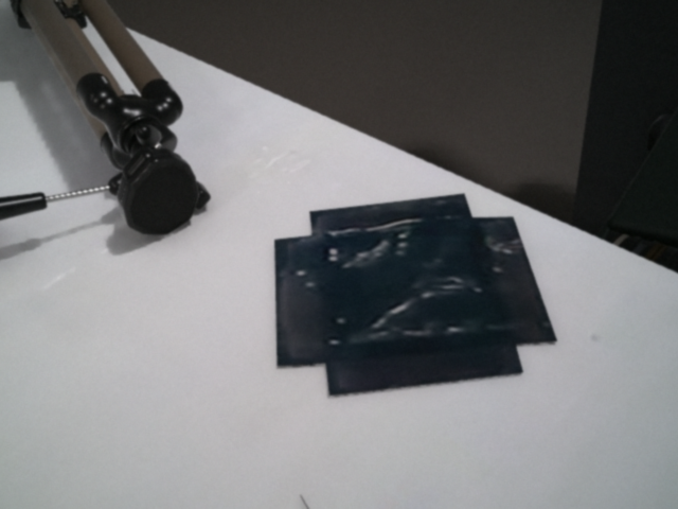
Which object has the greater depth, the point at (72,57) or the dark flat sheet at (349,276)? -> point at (72,57)
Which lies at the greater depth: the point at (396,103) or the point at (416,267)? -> point at (396,103)
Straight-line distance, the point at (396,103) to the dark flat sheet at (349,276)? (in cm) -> 144.5
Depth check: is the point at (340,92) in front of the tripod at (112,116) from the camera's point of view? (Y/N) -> N
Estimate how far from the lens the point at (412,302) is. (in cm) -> 46.9
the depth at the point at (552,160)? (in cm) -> 167.3
